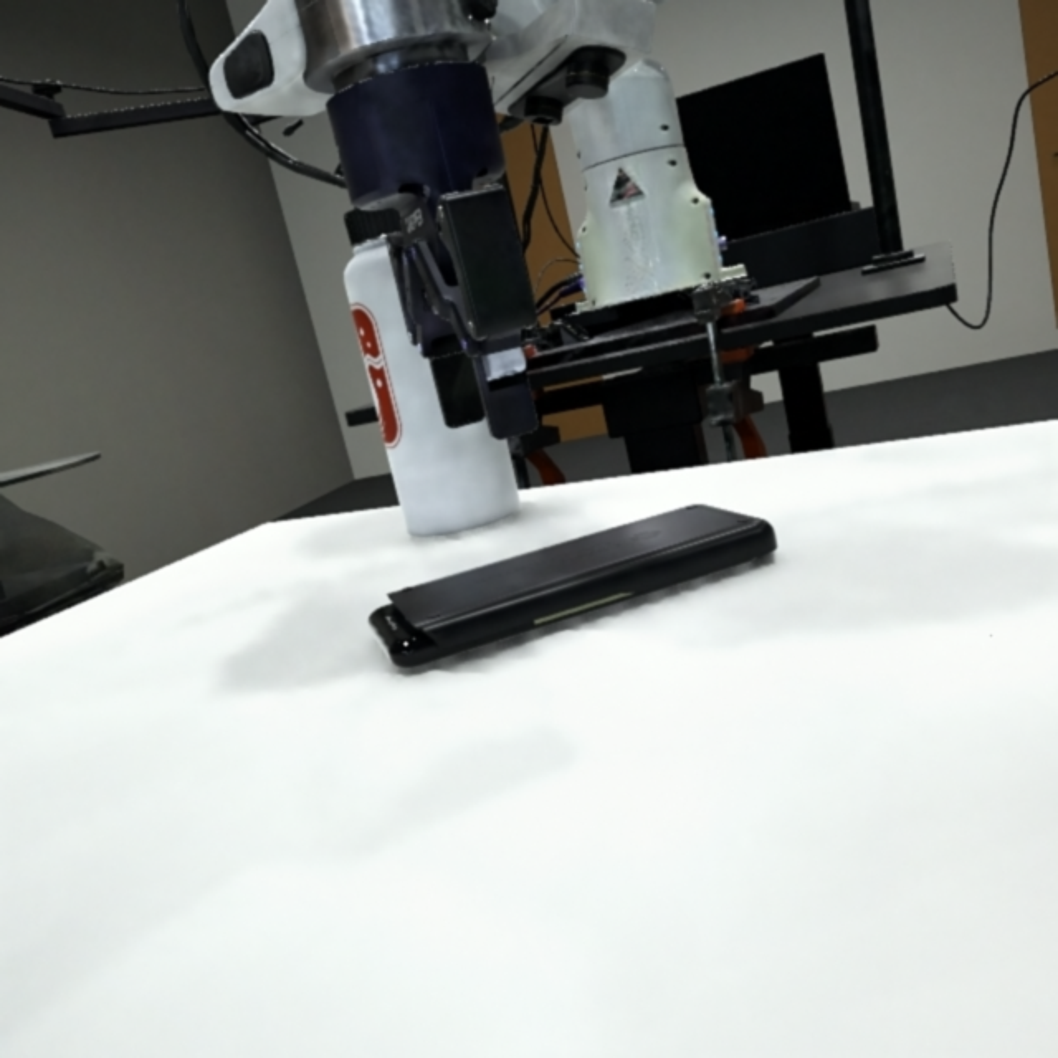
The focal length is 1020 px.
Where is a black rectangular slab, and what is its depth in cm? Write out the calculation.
Position in the image: (645, 559)
Endpoints: (410, 623), (765, 520)
Size in pixels = √((765 - 410)² + (623 - 520)²) = 370 px
Actual size ≈ 18.3 cm
Distance = focal length × actual size / size in pixels = 1020 × 18.3 / 370 = 50.4 cm
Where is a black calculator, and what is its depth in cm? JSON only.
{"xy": [412, 648], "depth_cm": 45.8}
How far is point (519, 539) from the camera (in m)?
0.680
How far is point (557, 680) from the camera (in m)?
0.414
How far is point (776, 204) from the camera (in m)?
1.671
